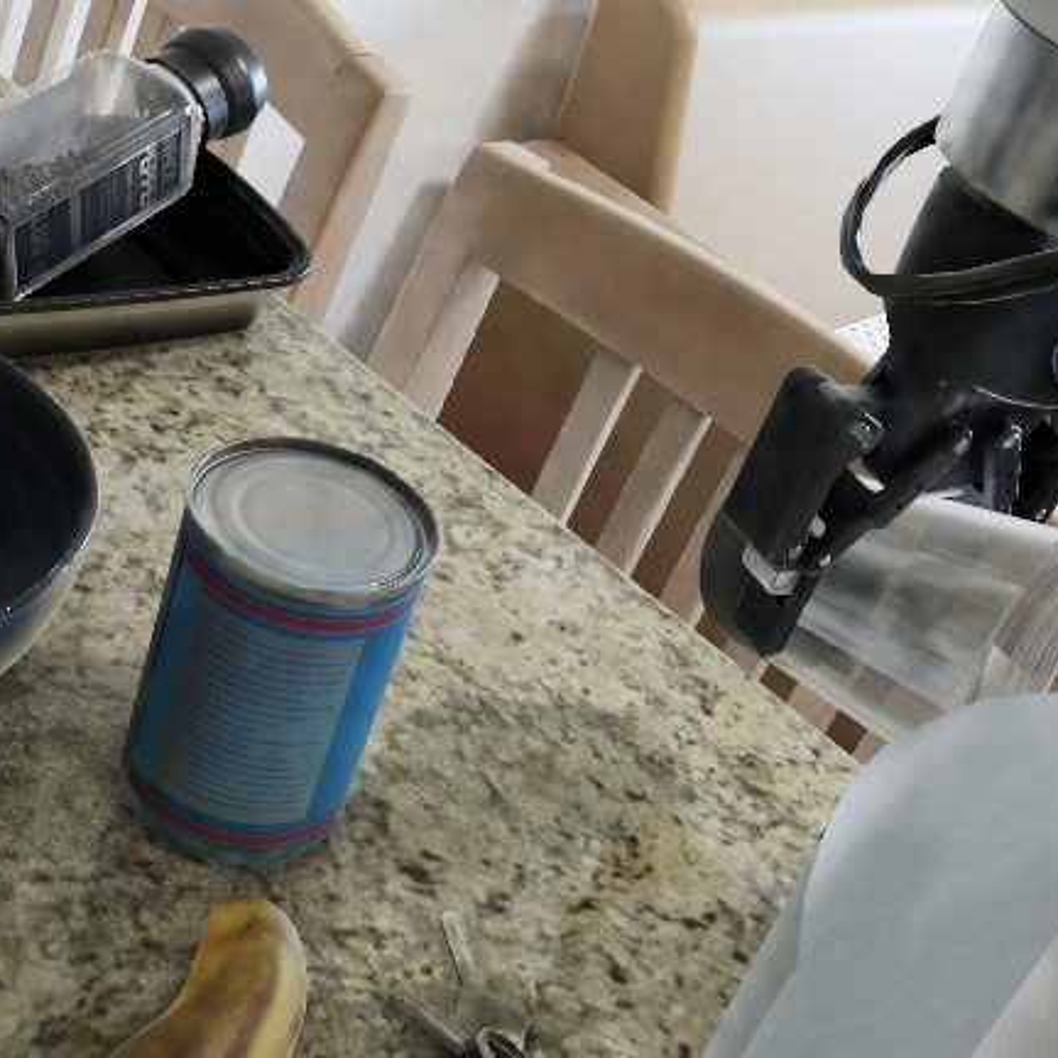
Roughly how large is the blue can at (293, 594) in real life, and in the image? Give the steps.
Physical span ≈ 13.3 cm
Edges: (230, 864), (330, 443)
Span in the image = √((330 - 230)² + (864 - 443)²) = 433 px
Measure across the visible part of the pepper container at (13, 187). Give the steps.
Physical span ≈ 7.3 cm
Edges: (12, 94), (94, 251)
Span in the image = √((94 - 12)² + (251 - 94)²) = 177 px
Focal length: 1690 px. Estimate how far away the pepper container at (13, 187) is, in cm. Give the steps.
Depth = focal length × physical span / span in the image = 1690 × 7.3 / 177 = 69.7 cm
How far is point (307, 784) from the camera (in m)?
0.515
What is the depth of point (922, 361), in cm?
51.8
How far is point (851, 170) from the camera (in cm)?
209.5
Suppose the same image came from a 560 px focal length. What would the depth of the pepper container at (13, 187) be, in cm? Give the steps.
Depth = focal length × physical span / span in the image = 560 × 7.3 / 177 = 23.1 cm
